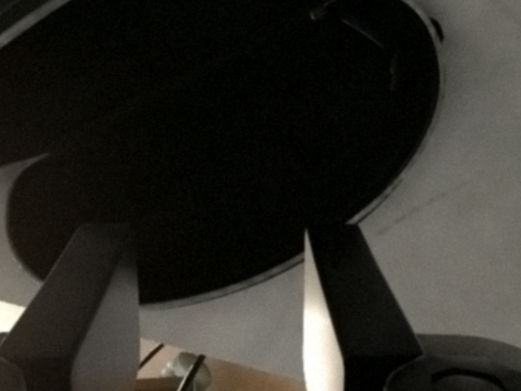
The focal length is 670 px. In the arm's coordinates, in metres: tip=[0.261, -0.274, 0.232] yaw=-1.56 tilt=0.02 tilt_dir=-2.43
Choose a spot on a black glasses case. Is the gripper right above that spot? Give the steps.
Black glasses case: pixel (134, 68)
Where the gripper would land: (221, 108)
Error right in the picture ≈ -0.030 m
Error up in the picture ≈ 0.016 m
Picture right, in the arm's axes = (cos(yaw), sin(yaw)) = (cos(-1.56), sin(-1.56)) = (0.011, -1.000)
Picture up, in the arm's axes = (-sin(yaw), cos(yaw)) = (1.000, 0.011)
Move = error right * picture right + error up * picture up = -0.030 * (0.011, -1.000) + 0.016 * (1.000, 0.011) = (0.016, 0.030) m
Goal = tip + move = (0.261, -0.274) + (0.016, 0.030) = (0.277, -0.244) m
Distance to move = sqrt(0.016^2 + 0.030^2) = 0.034 m
Lined up (within 0.02 m)? 0.034 >= 0.02, so no
